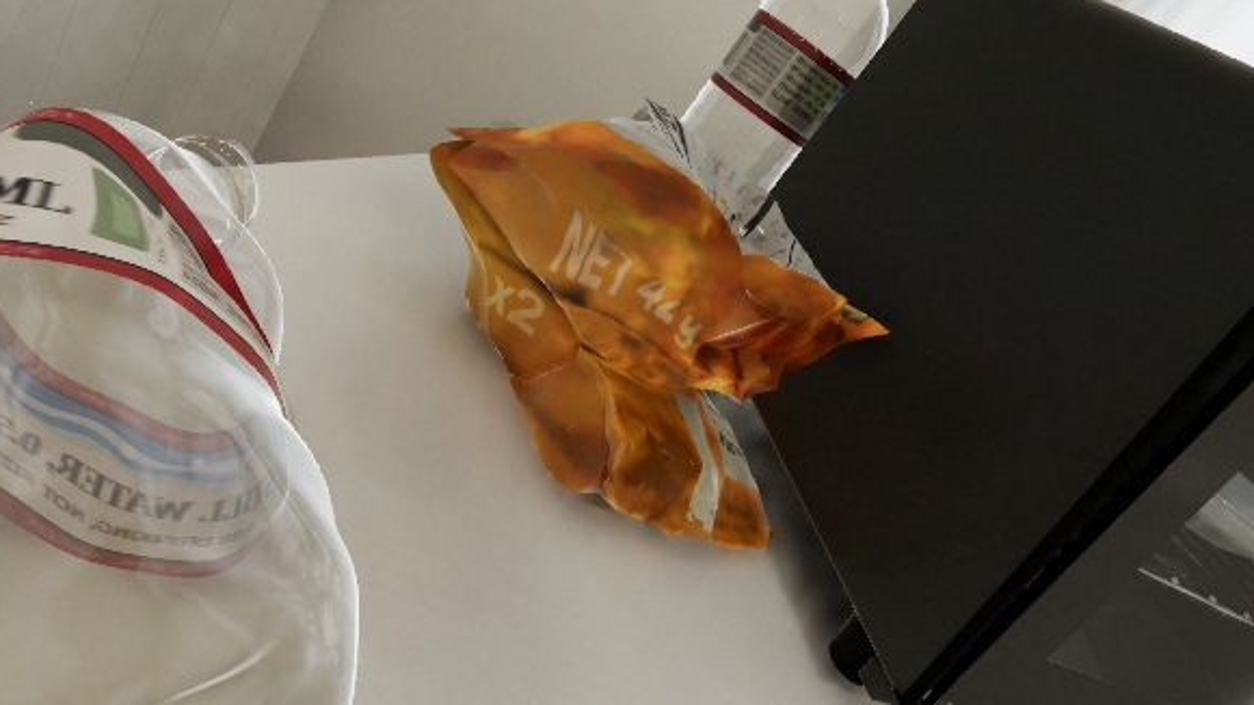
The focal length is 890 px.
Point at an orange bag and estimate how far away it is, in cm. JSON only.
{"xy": [643, 277], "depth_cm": 25.5}
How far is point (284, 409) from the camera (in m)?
0.161
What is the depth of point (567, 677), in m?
0.213
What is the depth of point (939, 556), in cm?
25.6
